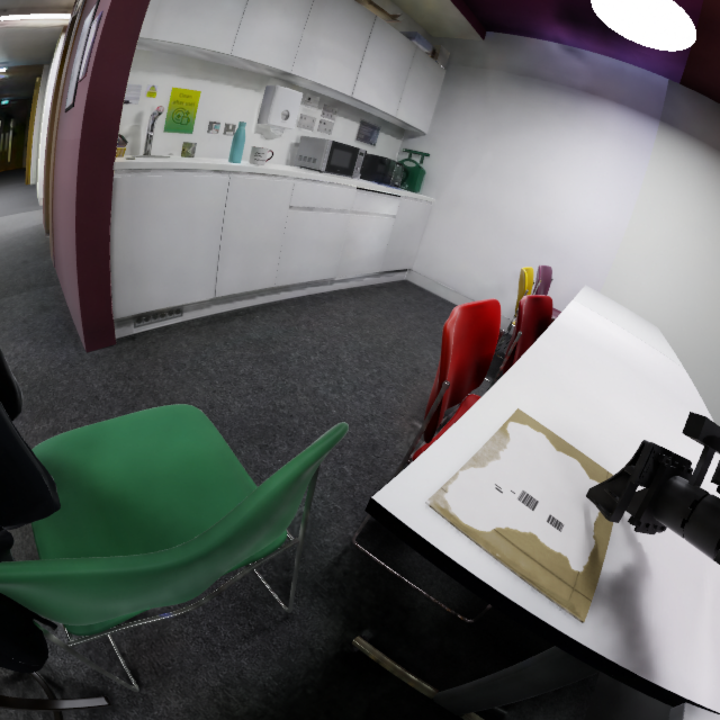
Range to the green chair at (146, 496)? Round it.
Its depth is about 22 inches.
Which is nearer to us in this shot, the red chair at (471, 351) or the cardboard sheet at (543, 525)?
The cardboard sheet is nearer.
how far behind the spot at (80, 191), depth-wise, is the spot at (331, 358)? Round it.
Roughly 37 inches.
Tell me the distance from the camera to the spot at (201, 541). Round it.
Roughly 9 inches.
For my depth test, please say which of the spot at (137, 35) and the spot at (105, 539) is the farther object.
the spot at (137, 35)
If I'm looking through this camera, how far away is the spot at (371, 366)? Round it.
Approximately 79 inches.
